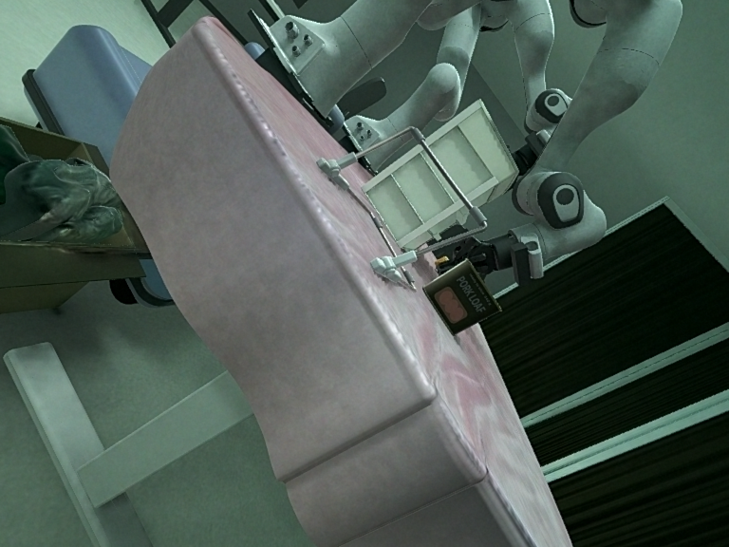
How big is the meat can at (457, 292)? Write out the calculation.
Real size ≈ 9.3 cm
Edge pixels: (445, 273), (477, 323)
Apparent size = √((477 − 445)² + (323 − 273)²) = 59 px
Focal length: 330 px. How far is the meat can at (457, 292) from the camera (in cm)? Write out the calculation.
Depth = focal length × real size / apparent size = 330 × 9.3 / 59 = 52.0 cm
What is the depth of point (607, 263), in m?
1.57
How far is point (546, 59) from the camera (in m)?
1.06
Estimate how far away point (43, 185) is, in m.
0.54
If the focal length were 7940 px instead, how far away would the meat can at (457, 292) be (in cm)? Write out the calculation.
Depth = focal length × real size / apparent size = 7940 × 9.3 / 59 = 1251.6 cm
